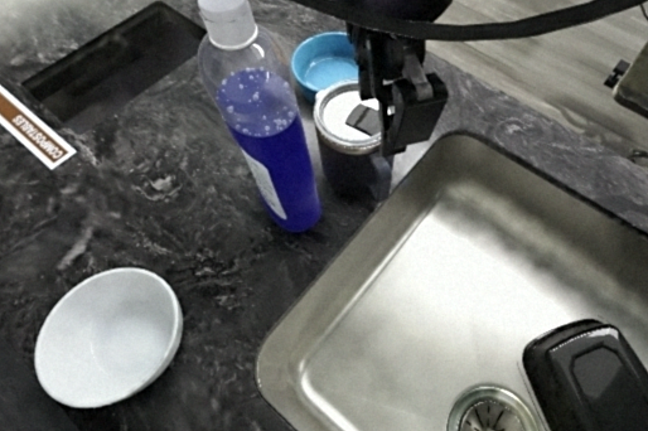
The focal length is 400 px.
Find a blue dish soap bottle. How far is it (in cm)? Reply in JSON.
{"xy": [267, 101], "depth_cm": 27.6}
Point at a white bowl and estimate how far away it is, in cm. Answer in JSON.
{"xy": [121, 316], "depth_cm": 40.5}
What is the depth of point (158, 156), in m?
0.505
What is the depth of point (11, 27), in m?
0.612
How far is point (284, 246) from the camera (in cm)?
45.2
